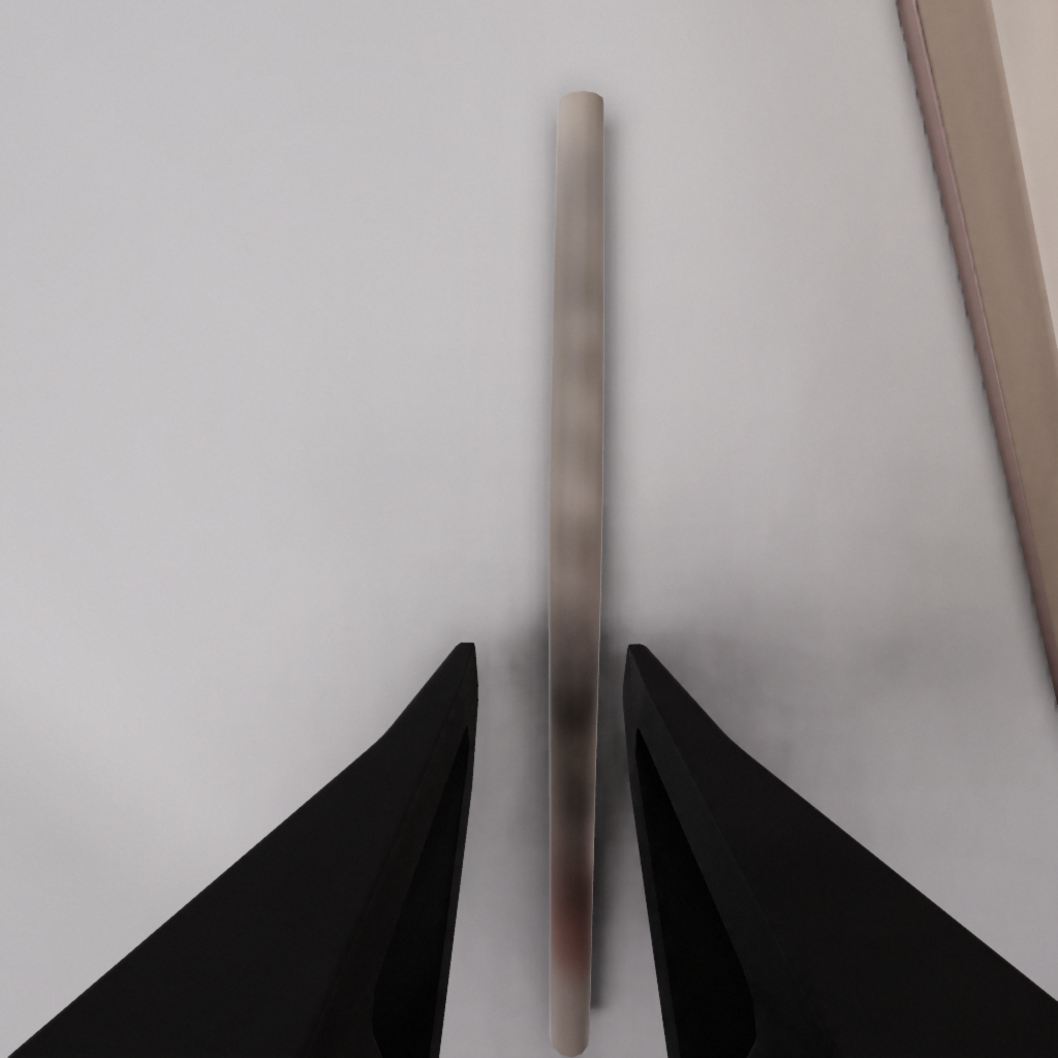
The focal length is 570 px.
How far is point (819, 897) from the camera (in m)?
0.048
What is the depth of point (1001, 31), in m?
0.087
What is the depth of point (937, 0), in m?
0.094
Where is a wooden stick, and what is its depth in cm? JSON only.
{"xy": [578, 728], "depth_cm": 11.7}
